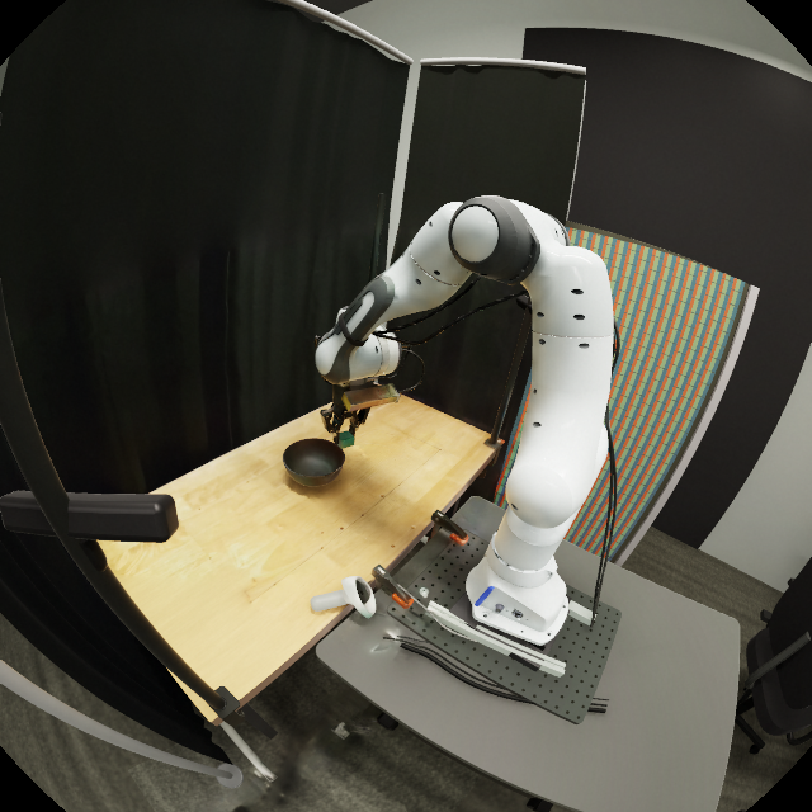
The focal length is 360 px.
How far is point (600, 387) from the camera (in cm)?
40.8
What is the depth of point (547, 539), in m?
0.512
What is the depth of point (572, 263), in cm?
37.2
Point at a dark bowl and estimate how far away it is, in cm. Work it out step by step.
Pixel: (320, 461)
Edge pixels: (283, 462), (343, 462)
Size in pixels = 343 - 283 = 60 px
Real size ≈ 16.6 cm
Distance = focal length * real size / size in pixels = 360 * 16.6 / 60 = 99.6 cm
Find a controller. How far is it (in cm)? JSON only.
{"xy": [364, 602], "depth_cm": 63.8}
